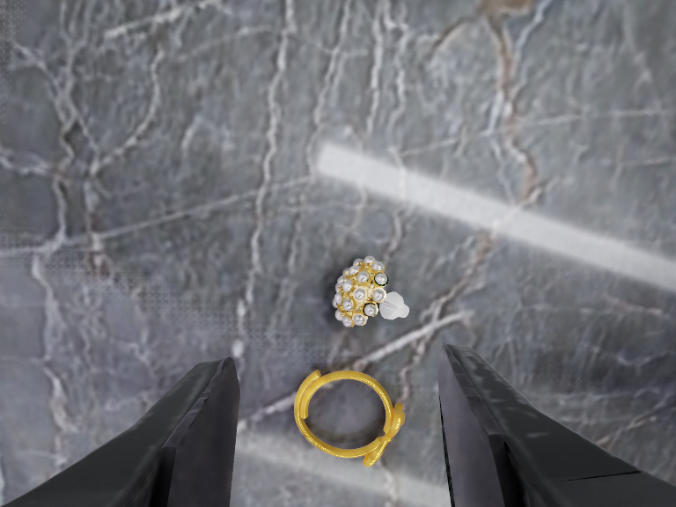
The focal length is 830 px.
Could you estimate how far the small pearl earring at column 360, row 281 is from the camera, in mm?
165 mm

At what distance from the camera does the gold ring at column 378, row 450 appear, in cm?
18.3 cm

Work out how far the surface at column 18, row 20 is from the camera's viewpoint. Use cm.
15.7 cm

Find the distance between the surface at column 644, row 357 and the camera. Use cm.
18.2 cm

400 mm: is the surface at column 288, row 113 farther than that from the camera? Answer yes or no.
no

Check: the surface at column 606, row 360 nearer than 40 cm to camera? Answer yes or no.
yes

